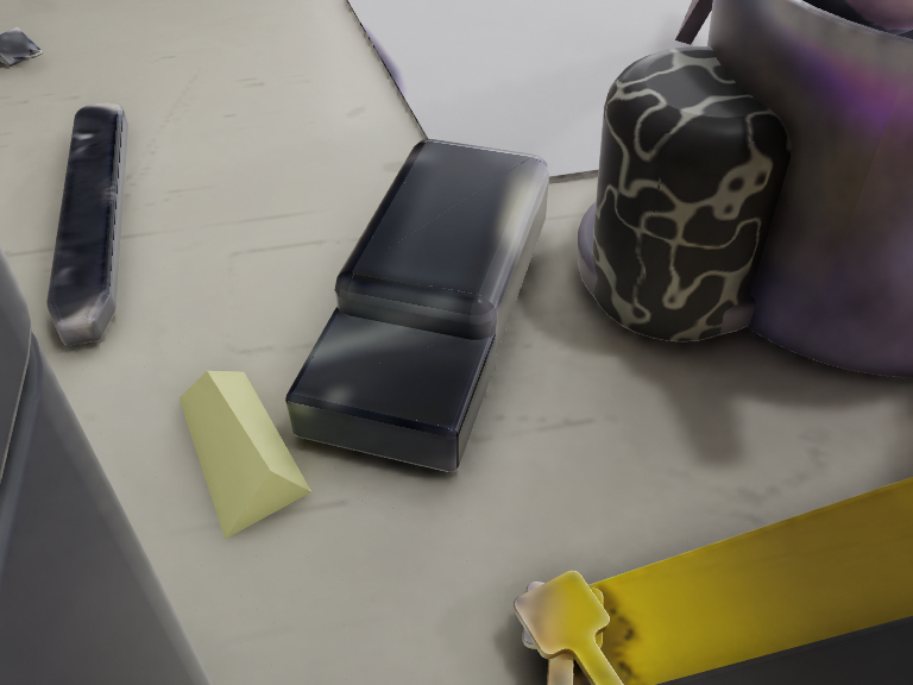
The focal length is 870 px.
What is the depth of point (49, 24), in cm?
39.6
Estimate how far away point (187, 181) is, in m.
0.307
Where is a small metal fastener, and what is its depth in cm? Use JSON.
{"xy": [10, 49], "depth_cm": 37.0}
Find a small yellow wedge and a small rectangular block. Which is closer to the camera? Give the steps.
Small yellow wedge: at (269, 475), depth ≈ 20.3 cm
Small rectangular block: at (438, 294), depth ≈ 22.4 cm
Depths: 20.3 < 22.4
Answer: small yellow wedge
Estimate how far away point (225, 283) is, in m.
0.269
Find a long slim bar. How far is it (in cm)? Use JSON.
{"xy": [93, 134], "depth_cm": 31.2}
